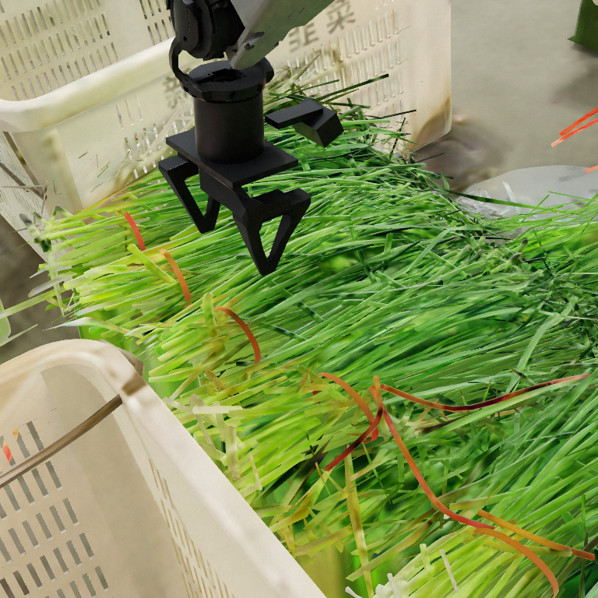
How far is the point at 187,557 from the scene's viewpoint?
3.023 ft

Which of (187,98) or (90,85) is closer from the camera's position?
(90,85)

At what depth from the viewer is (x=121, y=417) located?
0.901 m

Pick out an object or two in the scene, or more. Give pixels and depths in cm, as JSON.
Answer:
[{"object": "crate", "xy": [142, 452], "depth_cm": 88.9}]

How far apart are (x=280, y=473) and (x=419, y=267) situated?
37.8cm

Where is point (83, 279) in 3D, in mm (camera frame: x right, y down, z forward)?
(-215, -19, 1151)

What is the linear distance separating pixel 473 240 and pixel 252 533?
0.567m

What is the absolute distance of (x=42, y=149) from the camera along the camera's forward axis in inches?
51.02

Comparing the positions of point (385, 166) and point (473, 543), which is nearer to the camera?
point (473, 543)

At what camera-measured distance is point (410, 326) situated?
1054 mm

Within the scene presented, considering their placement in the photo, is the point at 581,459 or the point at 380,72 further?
the point at 380,72

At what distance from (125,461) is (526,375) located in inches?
14.25

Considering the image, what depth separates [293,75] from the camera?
1423 mm

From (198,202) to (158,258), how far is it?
166 millimetres

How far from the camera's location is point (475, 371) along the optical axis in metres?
1.018

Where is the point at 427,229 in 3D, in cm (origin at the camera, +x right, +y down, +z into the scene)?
(13.9, -7.5, 124.6)

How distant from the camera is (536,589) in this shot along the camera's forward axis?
2.604ft

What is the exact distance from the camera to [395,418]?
94.1cm
